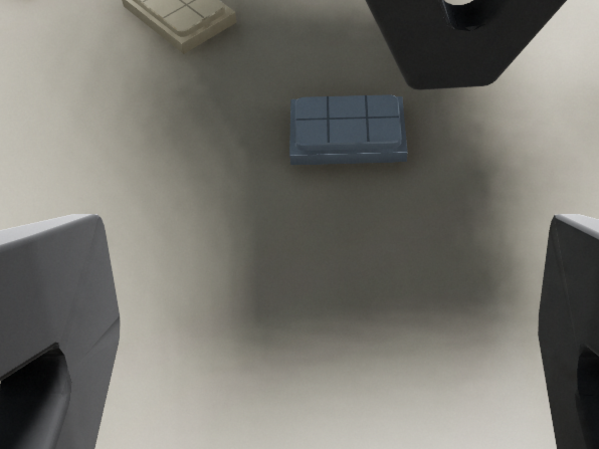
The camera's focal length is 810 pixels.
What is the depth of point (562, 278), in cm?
7.5
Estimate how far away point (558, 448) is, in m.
0.076
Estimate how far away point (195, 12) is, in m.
0.187
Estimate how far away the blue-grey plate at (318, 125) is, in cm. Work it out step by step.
True size ≈ 2.4 cm
Edge pixels: (290, 131), (404, 128)
Size in the image = √((404 - 290)² + (131 - 128)²) = 114 px
Depth = focal length × true size / size in the image = 810 × 2.4 / 114 = 17.1 cm
